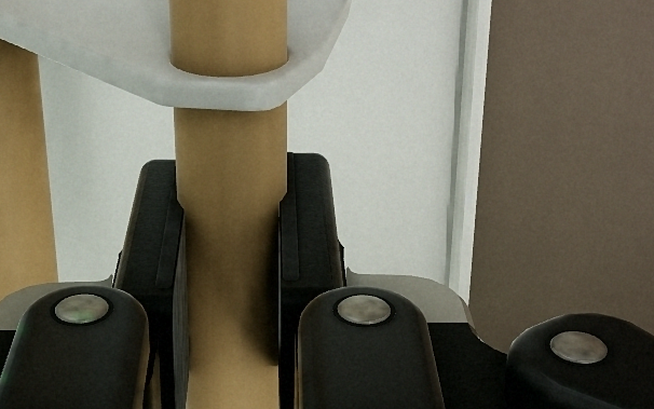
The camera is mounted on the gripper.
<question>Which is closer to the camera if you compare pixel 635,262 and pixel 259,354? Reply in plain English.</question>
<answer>Looks like pixel 259,354.</answer>
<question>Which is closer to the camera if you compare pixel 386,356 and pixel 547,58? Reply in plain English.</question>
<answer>Looks like pixel 386,356.</answer>
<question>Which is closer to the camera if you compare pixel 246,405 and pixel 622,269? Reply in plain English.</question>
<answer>Looks like pixel 246,405.</answer>
